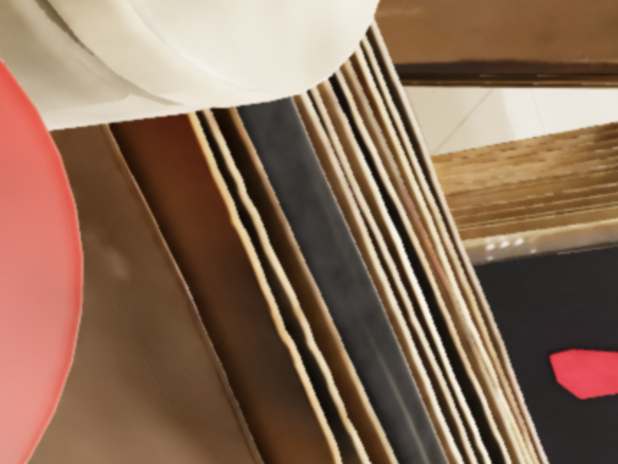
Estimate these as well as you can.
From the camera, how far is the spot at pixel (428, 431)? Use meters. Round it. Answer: approx. 0.52 m
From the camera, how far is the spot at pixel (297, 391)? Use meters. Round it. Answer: approx. 0.47 m
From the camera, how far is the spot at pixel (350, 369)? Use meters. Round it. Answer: approx. 0.49 m
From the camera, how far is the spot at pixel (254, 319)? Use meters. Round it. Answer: approx. 0.46 m
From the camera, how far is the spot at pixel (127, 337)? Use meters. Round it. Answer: approx. 0.52 m
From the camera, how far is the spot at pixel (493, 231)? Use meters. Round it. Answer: approx. 1.31 m
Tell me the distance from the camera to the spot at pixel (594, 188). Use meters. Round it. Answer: approx. 1.30 m
